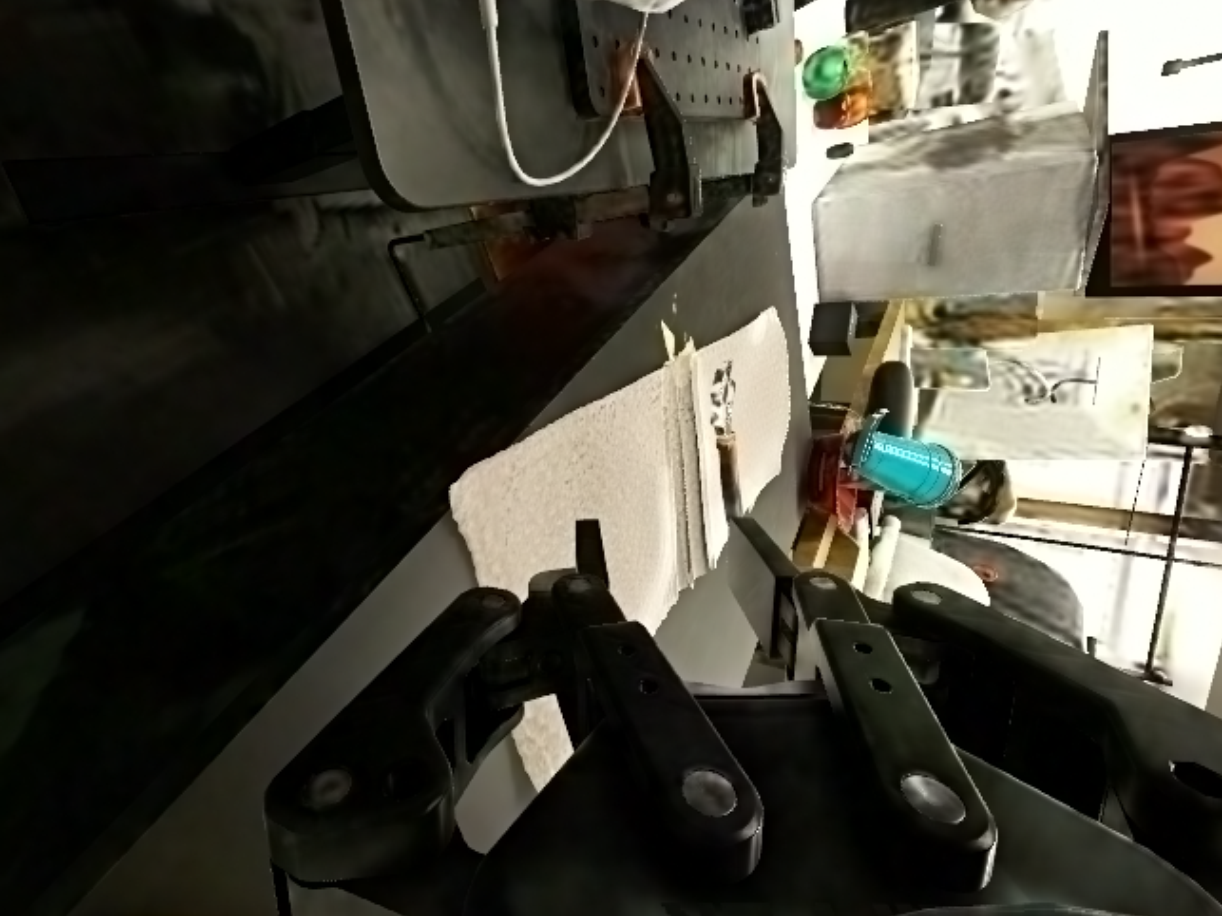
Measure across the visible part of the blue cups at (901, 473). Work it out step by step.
Real size ≈ 8.3 cm
Edge pixels: (897, 495), (908, 439)
Size in pixels = √((908 - 897)² + (495 - 439)²) = 57 px
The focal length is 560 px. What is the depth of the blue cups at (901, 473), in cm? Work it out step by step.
Depth = focal length · real size / size in pixels = 560 · 8.3 / 57 = 81.5 cm
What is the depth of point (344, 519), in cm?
32.0
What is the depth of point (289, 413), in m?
0.96
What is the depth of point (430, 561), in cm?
27.4
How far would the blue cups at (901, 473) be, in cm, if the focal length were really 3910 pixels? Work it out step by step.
Depth = focal length · real size / size in pixels = 3910 · 8.3 / 57 = 569.4 cm
